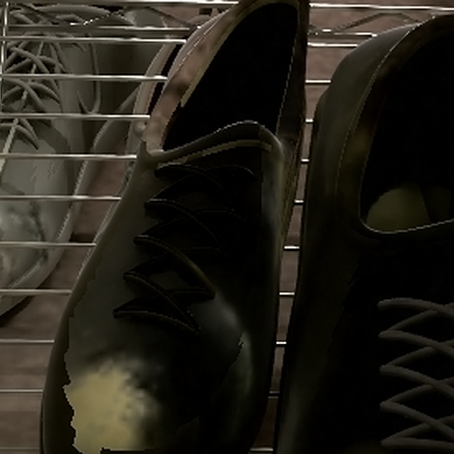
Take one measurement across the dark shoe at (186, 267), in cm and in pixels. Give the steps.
Real size ≈ 8.1 cm
Endpoints: (92, 250), (279, 285)
Size in pixels = √((279 - 92)² + (285 - 250)²) = 190 px
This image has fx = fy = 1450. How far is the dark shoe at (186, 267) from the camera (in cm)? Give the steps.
Depth = focal length × real size / size in pixels = 1450 × 8.1 / 190 = 61.8 cm
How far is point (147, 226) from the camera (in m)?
0.602
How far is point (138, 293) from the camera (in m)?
0.586
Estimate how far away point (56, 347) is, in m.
0.597
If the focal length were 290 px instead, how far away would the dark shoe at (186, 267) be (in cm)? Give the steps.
Depth = focal length × real size / size in pixels = 290 × 8.1 / 190 = 12.4 cm
